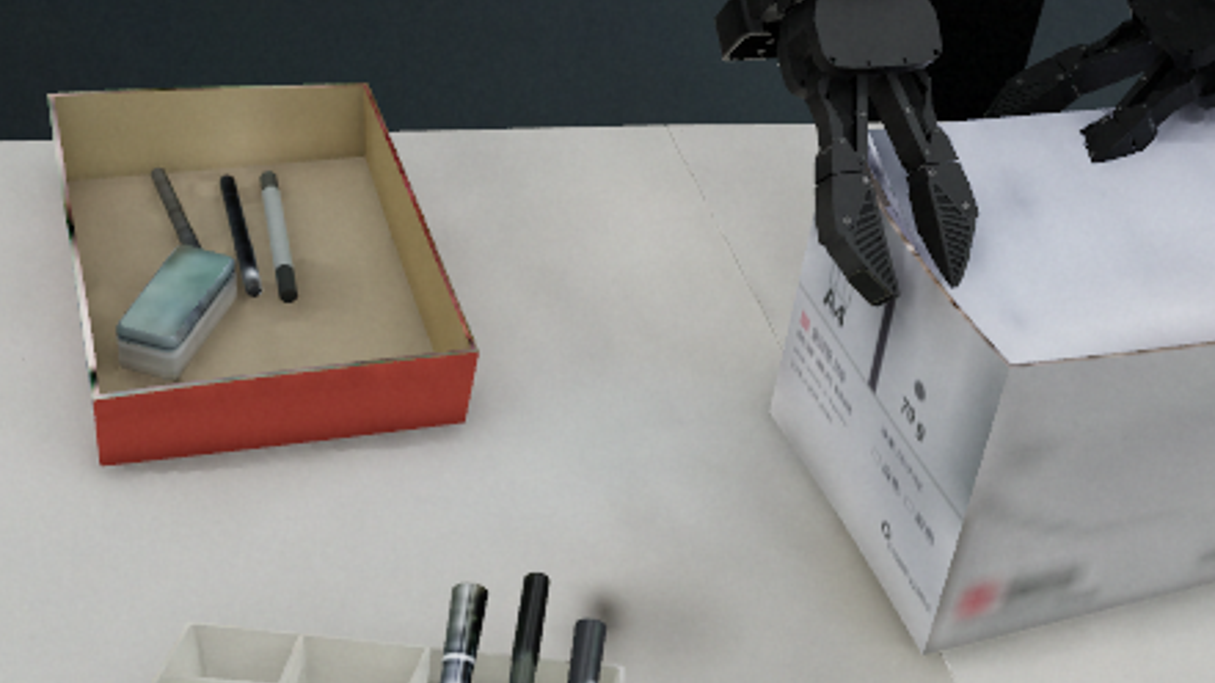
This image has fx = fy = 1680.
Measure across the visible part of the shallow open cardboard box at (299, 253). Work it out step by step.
True size ~ 24.2 cm
Edge pixels: (74, 281), (432, 237)
Size in the image = sqrt((432 - 74)**2 + (281 - 237)**2) = 361 px
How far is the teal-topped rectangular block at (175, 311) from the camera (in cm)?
115.9
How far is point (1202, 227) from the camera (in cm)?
104.2
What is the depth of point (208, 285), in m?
1.10
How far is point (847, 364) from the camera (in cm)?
104.5
